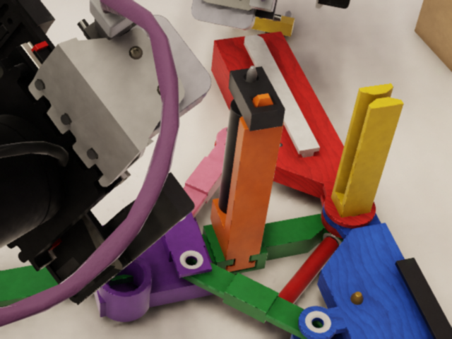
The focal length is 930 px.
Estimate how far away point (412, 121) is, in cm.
75.4
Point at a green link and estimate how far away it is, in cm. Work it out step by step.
Pixel: (283, 318)
Opposite edges: (242, 312), (257, 282)
Apparent size = √((257 − 242)² + (312 − 282)²) = 34 px
True size ≈ 2.1 cm
Depth = focal length × true size / apparent size = 930 × 2.1 / 34 = 57.4 cm
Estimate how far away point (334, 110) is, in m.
0.76
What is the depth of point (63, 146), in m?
0.44
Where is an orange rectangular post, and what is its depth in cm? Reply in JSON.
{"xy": [254, 179], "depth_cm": 56.4}
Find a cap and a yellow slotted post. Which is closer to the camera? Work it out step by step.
Cap: at (266, 116), depth ≈ 52.3 cm
Yellow slotted post: at (355, 197), depth ≈ 62.1 cm
Compare the depths: 52.3 < 62.1
Closer: cap
